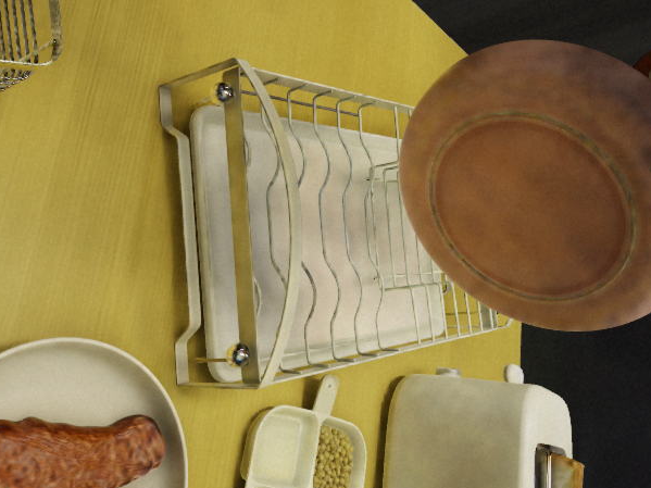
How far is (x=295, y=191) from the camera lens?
485mm

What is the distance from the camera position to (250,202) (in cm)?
62.5

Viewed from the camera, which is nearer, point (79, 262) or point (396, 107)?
point (79, 262)

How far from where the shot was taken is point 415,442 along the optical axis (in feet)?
2.39

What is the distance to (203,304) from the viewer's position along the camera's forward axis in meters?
0.57

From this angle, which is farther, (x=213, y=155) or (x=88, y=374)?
(x=213, y=155)

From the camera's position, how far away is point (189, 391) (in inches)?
22.35

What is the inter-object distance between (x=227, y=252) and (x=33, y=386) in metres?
0.20

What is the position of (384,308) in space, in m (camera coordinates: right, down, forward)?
(0.065, 0.071, 0.770)

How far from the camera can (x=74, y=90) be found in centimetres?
50.9

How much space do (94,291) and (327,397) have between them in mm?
264

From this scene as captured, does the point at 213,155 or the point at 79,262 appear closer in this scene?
the point at 79,262

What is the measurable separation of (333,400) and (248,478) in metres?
0.12

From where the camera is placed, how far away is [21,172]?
471mm

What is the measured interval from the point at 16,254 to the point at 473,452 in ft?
1.55

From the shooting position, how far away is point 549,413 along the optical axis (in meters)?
0.71

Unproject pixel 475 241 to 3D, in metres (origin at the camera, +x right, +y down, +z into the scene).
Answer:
(0.106, -0.002, 0.486)
